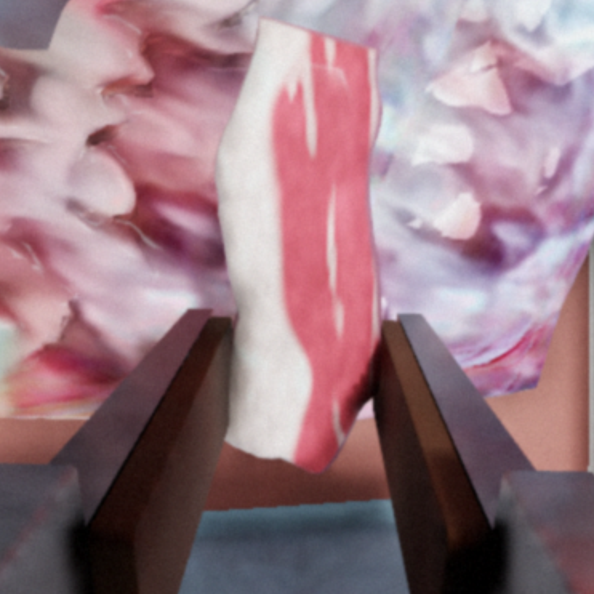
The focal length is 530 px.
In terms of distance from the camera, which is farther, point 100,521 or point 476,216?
point 476,216

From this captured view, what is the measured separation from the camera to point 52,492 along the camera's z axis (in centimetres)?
3.2

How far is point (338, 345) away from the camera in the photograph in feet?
0.236

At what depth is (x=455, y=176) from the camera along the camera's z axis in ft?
0.420

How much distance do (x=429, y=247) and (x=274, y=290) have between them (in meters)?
0.075

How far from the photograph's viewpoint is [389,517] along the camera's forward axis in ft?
0.530

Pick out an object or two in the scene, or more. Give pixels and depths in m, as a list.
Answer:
- meat slice [300, 122]: 0.064 m

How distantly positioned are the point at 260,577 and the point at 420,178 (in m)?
0.113

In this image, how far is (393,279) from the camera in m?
0.138

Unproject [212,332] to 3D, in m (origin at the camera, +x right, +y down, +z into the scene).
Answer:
(-0.011, 0.005, 0.073)

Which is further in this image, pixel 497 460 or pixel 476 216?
pixel 476 216

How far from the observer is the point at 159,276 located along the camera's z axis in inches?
5.46

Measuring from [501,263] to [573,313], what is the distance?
40 millimetres

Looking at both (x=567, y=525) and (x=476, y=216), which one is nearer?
(x=567, y=525)

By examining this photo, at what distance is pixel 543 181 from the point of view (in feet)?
0.421

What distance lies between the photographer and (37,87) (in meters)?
0.125

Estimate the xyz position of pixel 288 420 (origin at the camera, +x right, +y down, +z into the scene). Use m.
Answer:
(-0.001, 0.018, 0.076)

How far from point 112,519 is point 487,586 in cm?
2.7
